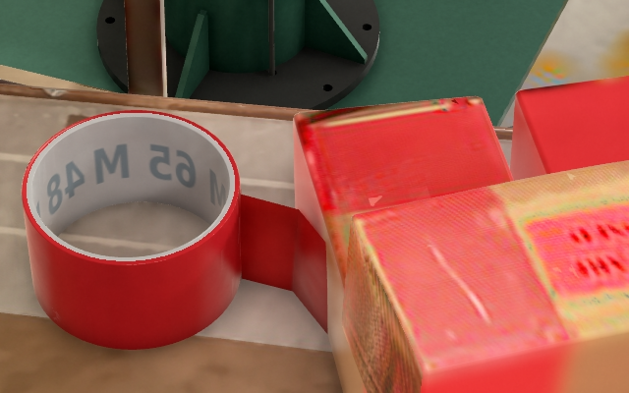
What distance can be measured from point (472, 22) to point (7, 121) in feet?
2.959

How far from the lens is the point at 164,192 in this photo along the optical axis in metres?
0.870

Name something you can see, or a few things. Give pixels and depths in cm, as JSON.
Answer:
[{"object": "red tape roll", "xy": [152, 311], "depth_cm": 80.2}]

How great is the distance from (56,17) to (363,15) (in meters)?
0.274

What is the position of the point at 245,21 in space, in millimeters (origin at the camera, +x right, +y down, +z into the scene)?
(-58, -147, 1651)

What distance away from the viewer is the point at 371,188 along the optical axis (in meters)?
0.796

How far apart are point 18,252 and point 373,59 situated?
0.895m

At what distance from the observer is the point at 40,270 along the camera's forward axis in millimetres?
810

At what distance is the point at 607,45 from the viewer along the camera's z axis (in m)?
2.121

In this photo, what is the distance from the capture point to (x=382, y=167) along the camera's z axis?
804 millimetres

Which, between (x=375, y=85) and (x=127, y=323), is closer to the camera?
(x=127, y=323)

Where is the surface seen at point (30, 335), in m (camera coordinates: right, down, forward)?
(-0.119, 0.058, 0.823)

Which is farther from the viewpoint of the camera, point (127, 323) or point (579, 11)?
point (579, 11)

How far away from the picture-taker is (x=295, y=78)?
1.690m

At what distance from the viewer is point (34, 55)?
1.719 meters

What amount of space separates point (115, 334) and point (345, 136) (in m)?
0.126

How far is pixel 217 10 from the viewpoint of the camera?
1.644 meters
